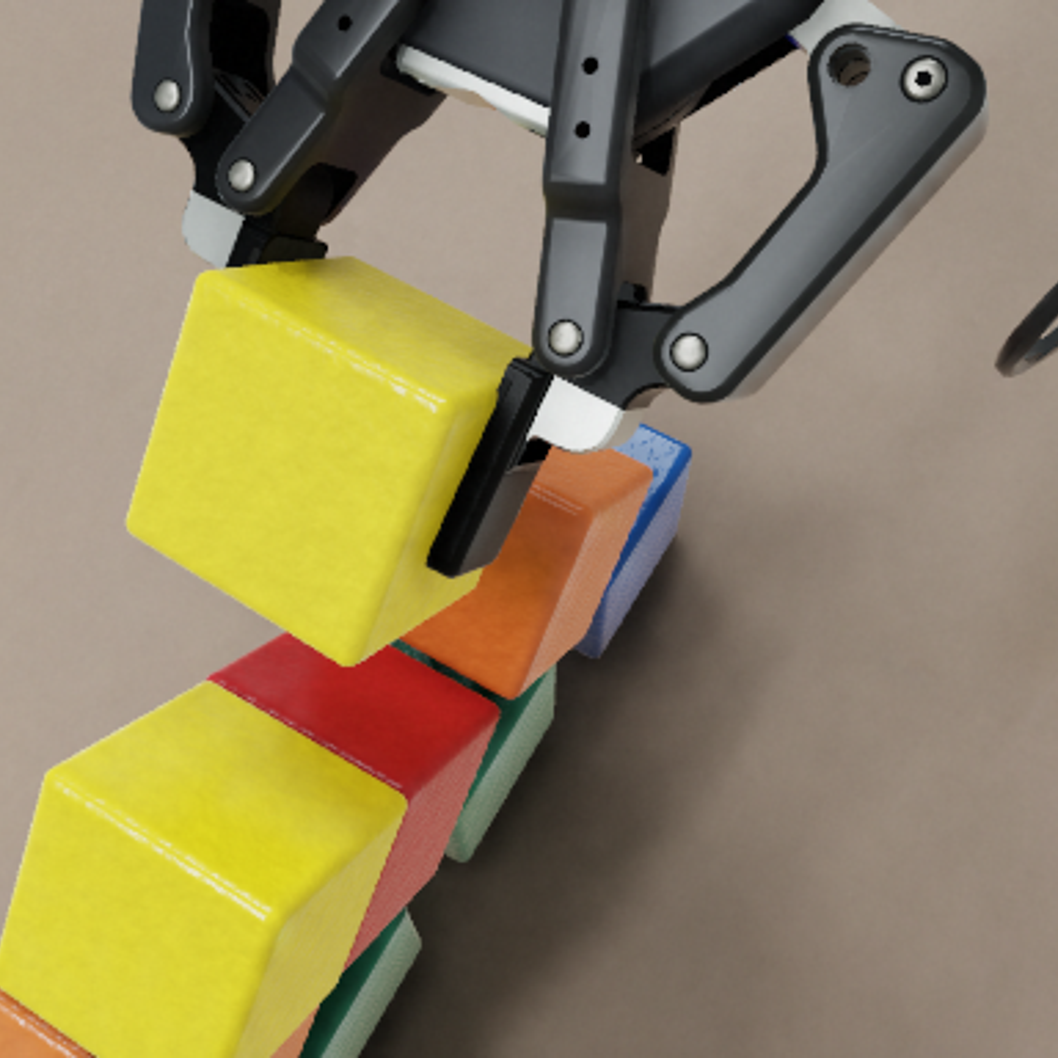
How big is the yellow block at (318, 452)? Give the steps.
Actual size ≈ 5.0 cm
Edges: (160, 406), (454, 492)
Size in pixels = √((454 − 160)² + (492 − 406)²) = 306 px
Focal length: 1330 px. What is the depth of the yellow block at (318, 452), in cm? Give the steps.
Distance from the camera = focal length × actual size / size in pixels = 1330 × 5.0 / 306 = 21.7 cm
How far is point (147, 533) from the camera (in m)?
0.225
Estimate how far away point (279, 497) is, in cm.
21.1
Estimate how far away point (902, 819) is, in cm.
34.9
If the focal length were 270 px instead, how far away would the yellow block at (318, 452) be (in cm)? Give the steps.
Distance from the camera = focal length × actual size / size in pixels = 270 × 5.0 / 306 = 4.4 cm
